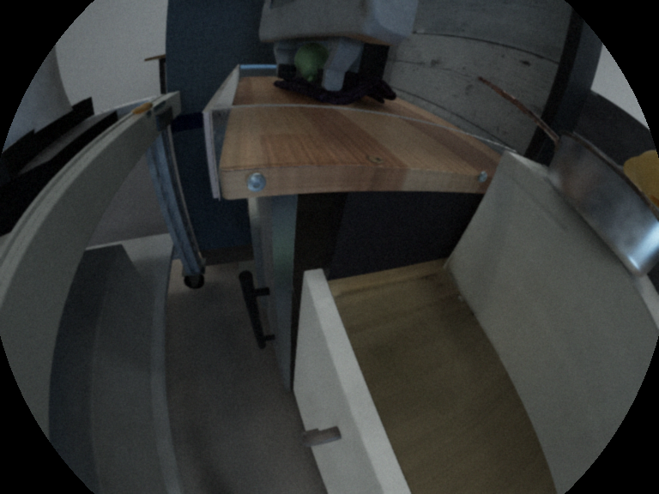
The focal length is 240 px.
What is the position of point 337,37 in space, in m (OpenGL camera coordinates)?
(0.006, 0.152, -0.122)

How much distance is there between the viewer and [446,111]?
0.775 ft

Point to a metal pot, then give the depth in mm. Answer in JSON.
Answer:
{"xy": [581, 173], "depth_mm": 55}

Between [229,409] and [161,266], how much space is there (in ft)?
1.110

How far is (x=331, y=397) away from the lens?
120 millimetres

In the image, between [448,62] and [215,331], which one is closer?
[448,62]

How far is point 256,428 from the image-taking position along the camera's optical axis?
1.230 ft

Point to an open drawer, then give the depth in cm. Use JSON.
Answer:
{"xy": [365, 441], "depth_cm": 7.9}

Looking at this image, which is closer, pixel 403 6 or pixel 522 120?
pixel 403 6

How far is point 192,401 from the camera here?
38.0cm

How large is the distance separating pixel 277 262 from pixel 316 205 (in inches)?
14.35

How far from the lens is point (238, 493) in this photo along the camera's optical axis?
0.839 feet

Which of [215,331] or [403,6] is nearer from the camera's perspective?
[403,6]

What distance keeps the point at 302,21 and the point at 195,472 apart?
2.336ft

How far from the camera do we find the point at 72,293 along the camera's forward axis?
0.173 meters

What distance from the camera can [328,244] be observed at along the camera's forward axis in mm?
132

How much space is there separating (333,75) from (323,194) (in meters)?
0.362

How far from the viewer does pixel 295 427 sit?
391 millimetres

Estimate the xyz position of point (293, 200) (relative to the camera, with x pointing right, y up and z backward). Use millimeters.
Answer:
(-16, 21, -102)
